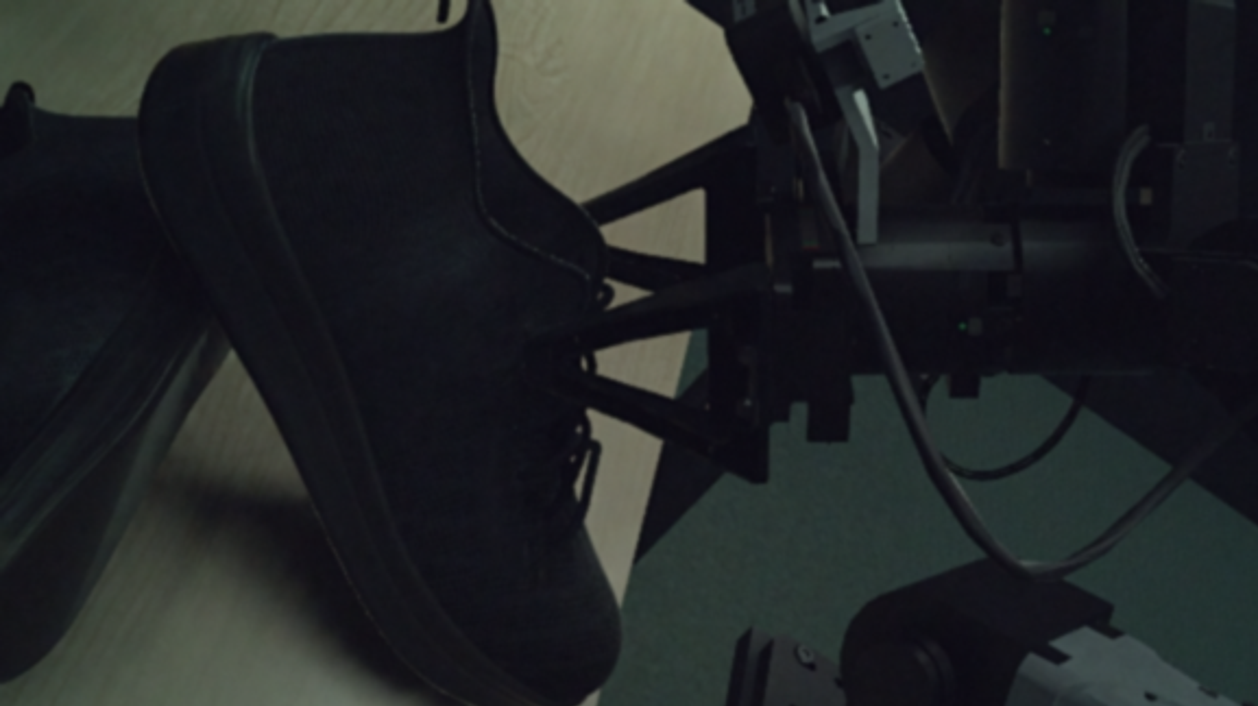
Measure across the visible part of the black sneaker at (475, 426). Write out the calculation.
Actual span ≈ 25.8 cm
Edge pixels: (290, 37), (600, 688)
Apparent span = √((600 - 290)² + (688 - 37)²) = 721 px
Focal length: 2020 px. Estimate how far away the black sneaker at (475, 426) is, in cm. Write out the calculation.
Distance from the camera = focal length · actual span / apparent span = 2020 · 25.8 / 721 = 72.3 cm
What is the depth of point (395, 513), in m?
0.68
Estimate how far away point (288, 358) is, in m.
0.66
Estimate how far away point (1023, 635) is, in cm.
67.9
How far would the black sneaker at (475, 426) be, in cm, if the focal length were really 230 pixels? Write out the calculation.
Distance from the camera = focal length · actual span / apparent span = 230 · 25.8 / 721 = 8.2 cm
